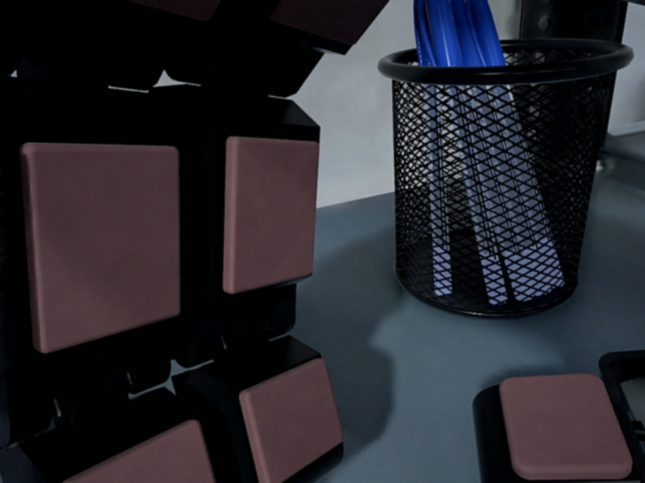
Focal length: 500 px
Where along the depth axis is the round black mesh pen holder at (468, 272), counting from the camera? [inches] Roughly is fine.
8 in
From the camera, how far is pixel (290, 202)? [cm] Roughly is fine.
10 cm
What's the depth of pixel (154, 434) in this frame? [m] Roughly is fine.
0.08 m
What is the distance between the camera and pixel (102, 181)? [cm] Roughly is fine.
7 cm
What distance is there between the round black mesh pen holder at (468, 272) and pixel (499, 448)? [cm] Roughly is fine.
11 cm
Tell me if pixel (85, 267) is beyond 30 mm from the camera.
yes
